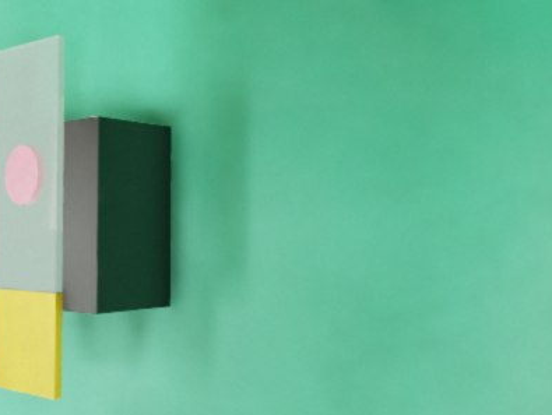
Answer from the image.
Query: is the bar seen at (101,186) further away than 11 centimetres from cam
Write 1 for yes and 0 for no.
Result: 1
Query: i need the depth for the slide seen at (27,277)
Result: Roughly 16.7 centimetres.
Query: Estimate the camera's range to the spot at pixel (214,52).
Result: I'd say 16.4 centimetres.
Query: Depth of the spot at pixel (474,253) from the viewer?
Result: 12.5 centimetres or so.
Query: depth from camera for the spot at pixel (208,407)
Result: That's 16.3 centimetres.
